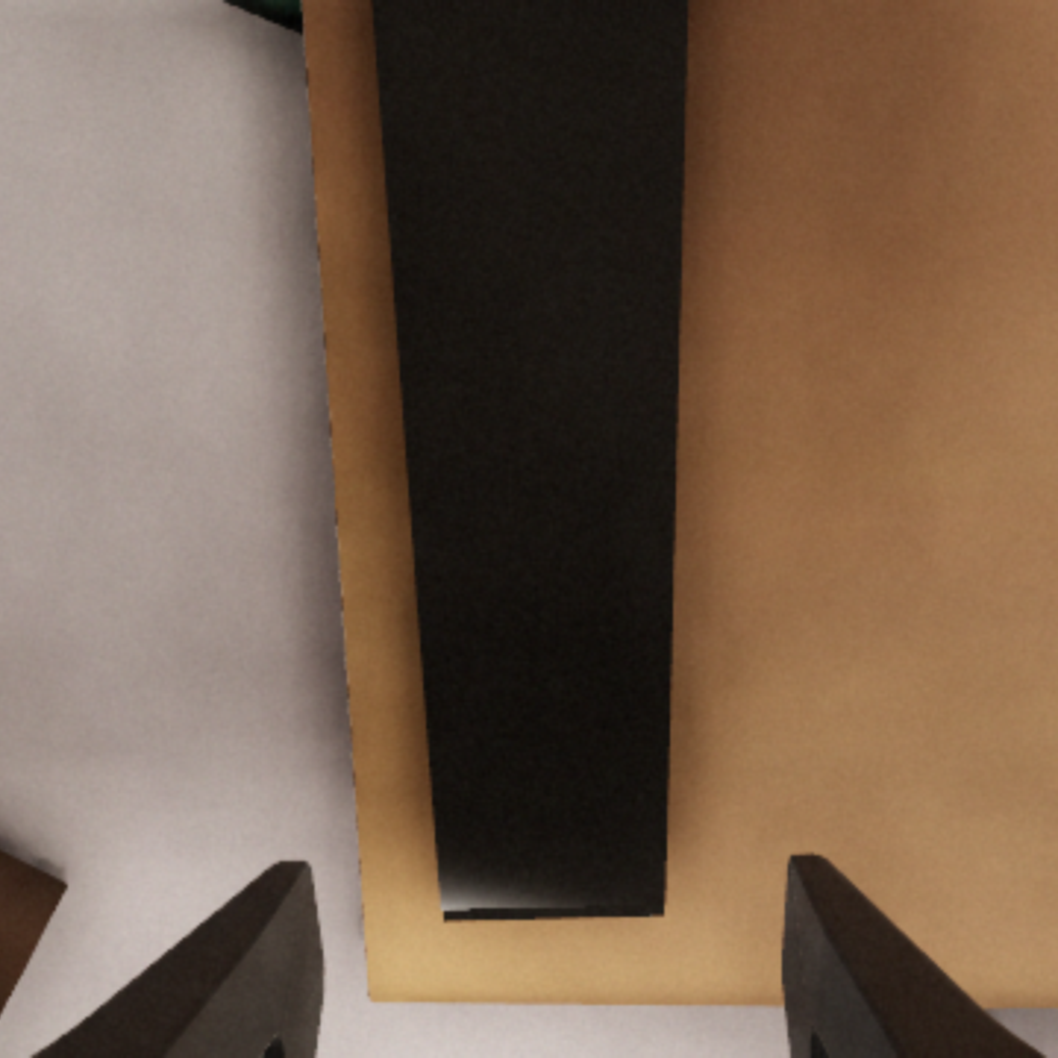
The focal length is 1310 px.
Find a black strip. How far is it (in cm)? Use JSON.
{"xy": [506, 336], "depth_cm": 11.1}
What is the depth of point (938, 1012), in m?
0.081
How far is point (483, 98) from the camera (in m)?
0.102
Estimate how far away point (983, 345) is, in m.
0.116
